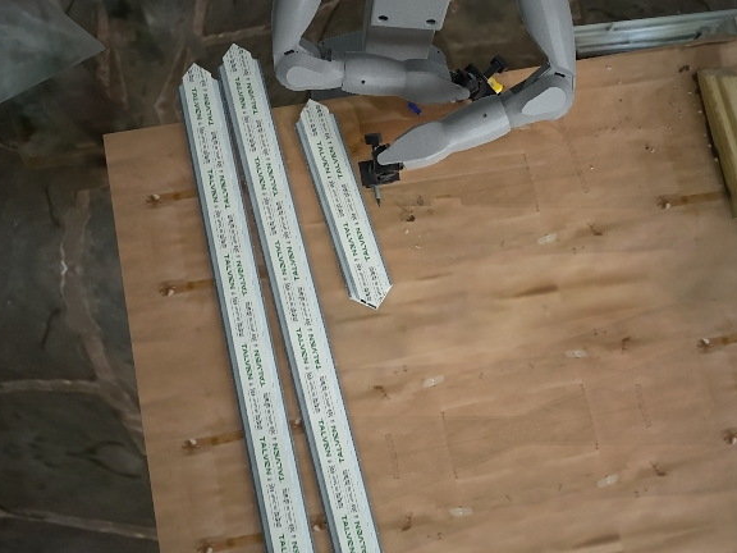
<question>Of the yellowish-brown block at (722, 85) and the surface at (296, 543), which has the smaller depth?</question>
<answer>surface at (296, 543)</answer>
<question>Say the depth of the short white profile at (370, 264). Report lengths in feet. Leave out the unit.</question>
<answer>7.6</answer>
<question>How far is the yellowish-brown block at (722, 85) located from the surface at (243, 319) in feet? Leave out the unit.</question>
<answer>5.0</answer>
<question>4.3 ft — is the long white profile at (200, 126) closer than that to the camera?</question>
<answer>no</answer>
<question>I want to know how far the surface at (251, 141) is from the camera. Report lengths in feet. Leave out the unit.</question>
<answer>7.8</answer>
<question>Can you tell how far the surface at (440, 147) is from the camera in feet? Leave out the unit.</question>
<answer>6.9</answer>
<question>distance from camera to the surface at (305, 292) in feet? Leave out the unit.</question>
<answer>7.5</answer>
